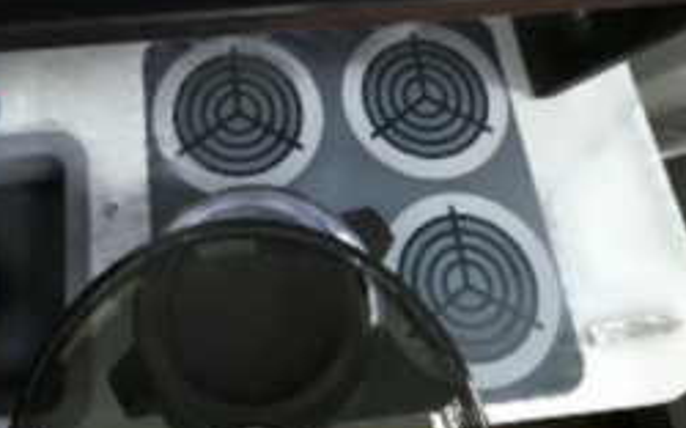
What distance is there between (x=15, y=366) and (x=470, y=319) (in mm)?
313

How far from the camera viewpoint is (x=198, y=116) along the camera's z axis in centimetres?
28.8

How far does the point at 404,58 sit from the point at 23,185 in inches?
12.13

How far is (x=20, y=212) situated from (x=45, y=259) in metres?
0.042

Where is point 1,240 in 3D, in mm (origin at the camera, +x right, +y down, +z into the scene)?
(-264, 21, 301)

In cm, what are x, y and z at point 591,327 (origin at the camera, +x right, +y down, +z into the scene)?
(14.0, 6.1, 34.1)

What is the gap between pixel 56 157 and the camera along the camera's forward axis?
25.9 centimetres

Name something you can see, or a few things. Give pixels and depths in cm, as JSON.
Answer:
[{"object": "thin strip", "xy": [643, 330], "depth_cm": 35.0}]

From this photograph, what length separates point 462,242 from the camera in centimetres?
32.9

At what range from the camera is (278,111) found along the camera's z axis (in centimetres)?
30.4

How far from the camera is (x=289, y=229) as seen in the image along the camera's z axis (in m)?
0.129

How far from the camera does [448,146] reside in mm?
335

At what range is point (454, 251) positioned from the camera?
1.073 ft

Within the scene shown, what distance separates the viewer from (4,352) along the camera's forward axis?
0.298m
